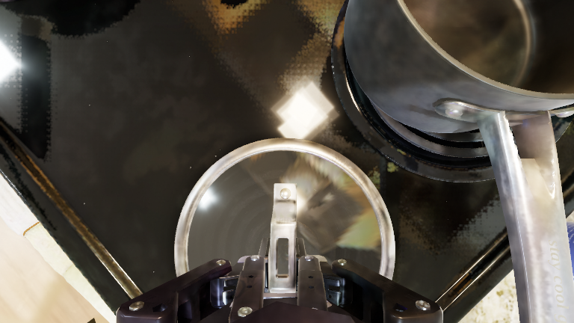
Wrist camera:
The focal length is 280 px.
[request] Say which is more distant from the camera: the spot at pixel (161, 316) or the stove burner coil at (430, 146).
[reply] Seen from the camera, of the spot at pixel (161, 316) and the stove burner coil at (430, 146) the further one is the stove burner coil at (430, 146).
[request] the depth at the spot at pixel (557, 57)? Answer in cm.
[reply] The camera sees the spot at pixel (557, 57) at a depth of 21.9cm.
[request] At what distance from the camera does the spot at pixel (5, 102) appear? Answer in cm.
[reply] The spot at pixel (5, 102) lies at roughly 26.2cm from the camera.
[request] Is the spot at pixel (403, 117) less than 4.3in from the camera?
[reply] nope
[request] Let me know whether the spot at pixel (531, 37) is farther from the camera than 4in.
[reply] yep
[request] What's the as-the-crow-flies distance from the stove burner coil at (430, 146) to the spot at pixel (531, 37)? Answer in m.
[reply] A string stretched from the stove burner coil at (430, 146) to the spot at pixel (531, 37) would measure 0.130m.
